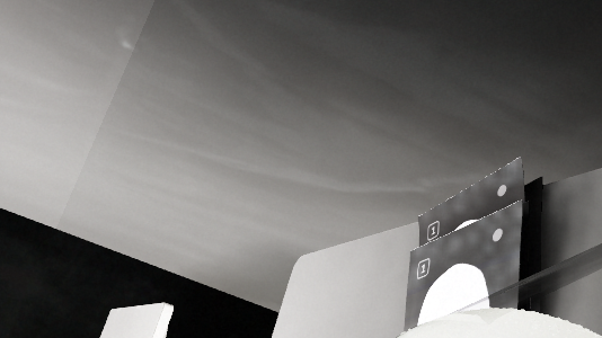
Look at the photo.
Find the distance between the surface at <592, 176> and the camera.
48.2 cm.

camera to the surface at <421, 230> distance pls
63.4 cm.

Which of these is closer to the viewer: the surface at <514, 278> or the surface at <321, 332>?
The surface at <514, 278>.

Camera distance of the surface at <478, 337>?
28.9 cm.

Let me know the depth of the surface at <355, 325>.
72.1 cm.

